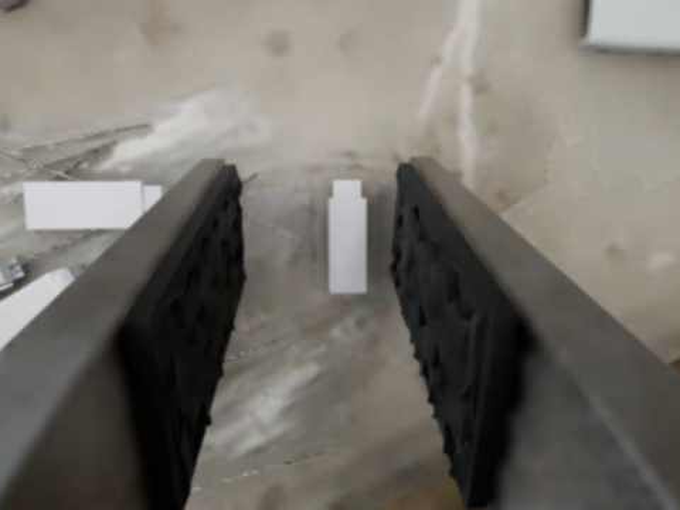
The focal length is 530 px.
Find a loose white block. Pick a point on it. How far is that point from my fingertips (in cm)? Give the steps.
Where the fingertips would meet: pixel (318, 224), depth ≈ 9.3 cm
Loose white block: pixel (344, 200), depth ≈ 10.2 cm
Ahead = object depth - fingertip depth = 10.2 - 9.3 = 0.9 cm
Right of the fingertips ≈ 0.5 cm
Down from the fingertips ≈ -0.5 cm
Straight-line distance = √(ahead² + right² + down²) = √(0.9² + 0.5² + (-0.5)²) = 1.1 cm
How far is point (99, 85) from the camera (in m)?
0.107
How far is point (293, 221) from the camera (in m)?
0.112
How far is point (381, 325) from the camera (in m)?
0.116
